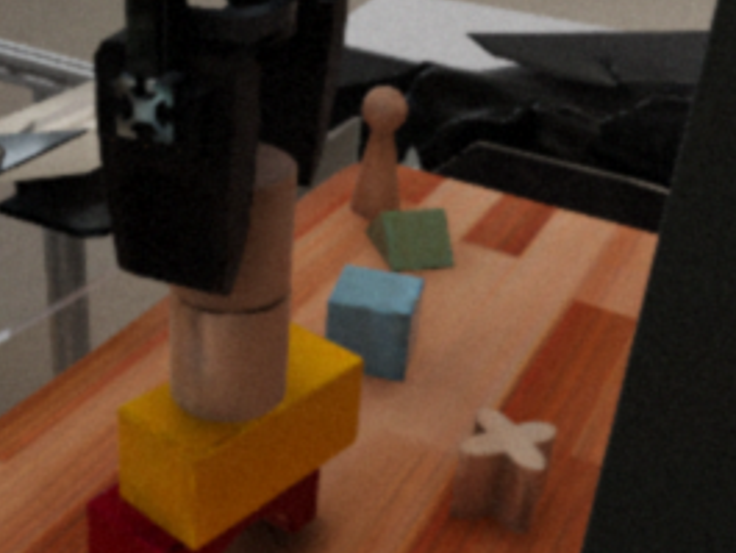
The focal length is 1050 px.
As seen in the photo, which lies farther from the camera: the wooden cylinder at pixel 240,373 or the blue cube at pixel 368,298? blue cube
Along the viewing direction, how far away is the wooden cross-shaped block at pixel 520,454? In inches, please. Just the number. 12.0
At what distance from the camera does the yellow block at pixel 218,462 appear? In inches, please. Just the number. 9.7
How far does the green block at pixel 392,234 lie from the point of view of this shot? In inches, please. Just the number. 17.8
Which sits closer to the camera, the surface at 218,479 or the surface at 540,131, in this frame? surface at 218,479
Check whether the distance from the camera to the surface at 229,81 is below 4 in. no
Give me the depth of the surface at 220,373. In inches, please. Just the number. 9.6
